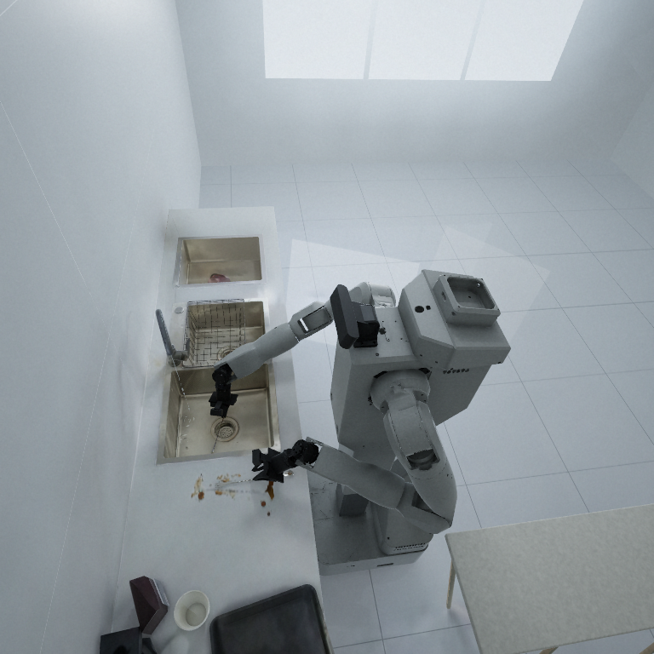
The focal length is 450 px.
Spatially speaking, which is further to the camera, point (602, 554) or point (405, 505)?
point (602, 554)

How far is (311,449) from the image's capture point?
54.75 inches

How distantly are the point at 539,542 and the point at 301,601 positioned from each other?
81.4cm

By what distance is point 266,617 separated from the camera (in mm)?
1259

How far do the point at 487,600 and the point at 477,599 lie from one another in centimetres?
3.1

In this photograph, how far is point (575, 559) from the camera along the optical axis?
4.824 ft

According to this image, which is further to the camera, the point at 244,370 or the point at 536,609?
the point at 244,370

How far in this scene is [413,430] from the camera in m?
1.052

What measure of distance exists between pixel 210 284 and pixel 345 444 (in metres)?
1.099

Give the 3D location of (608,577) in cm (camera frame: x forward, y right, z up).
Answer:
(143.9, 90.4, -80.5)

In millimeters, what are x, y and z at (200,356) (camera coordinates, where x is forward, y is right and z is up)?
(2057, -580, -135)

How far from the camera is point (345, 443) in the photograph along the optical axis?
4.584 feet

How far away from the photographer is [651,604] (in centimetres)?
139.7

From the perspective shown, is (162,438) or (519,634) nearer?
(519,634)

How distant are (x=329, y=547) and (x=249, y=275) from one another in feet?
4.553

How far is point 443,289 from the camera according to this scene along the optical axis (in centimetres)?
109.2

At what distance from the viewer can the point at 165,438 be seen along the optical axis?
63.04 inches
